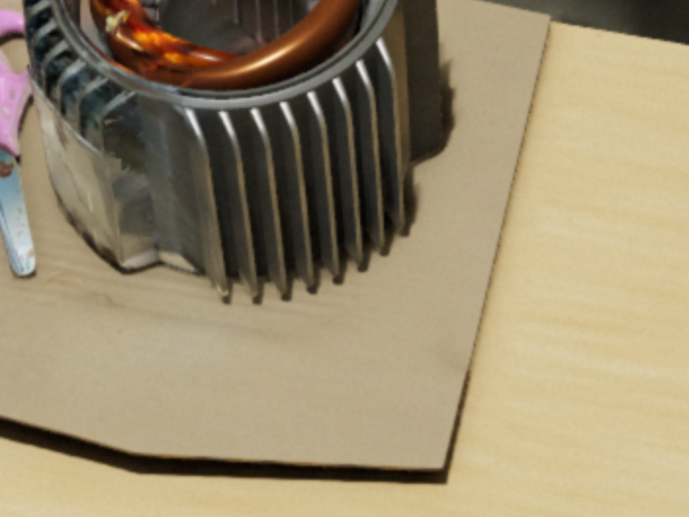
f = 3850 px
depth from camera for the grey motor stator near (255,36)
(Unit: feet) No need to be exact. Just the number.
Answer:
5
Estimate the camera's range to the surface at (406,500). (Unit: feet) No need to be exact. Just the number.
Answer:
5
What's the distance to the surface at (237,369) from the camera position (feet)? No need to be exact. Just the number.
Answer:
5
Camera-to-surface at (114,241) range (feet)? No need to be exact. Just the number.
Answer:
5
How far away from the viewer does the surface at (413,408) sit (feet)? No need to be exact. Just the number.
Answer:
5
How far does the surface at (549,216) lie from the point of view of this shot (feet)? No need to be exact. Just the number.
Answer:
5
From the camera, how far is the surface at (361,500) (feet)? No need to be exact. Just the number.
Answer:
5
